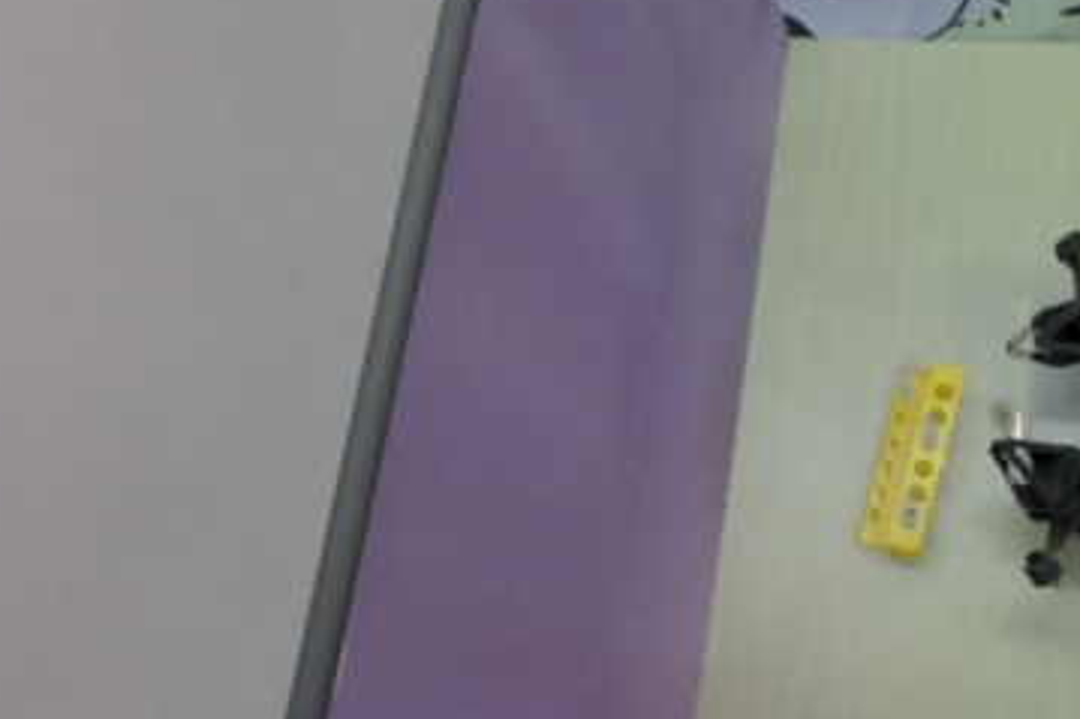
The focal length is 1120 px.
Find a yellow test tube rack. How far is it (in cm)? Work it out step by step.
Position in the image: (885, 494)
Edges: (887, 553), (935, 364)
Size in the image = √((935 − 887)² + (553 − 364)²) = 195 px
Physical size ≈ 24.5 cm
Depth = focal length × physical size ÷ size in the image = 1120 × 24.5 ÷ 195 = 140.7 cm
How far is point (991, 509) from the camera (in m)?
1.403
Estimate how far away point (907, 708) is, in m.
1.366
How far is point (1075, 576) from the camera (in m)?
1.363
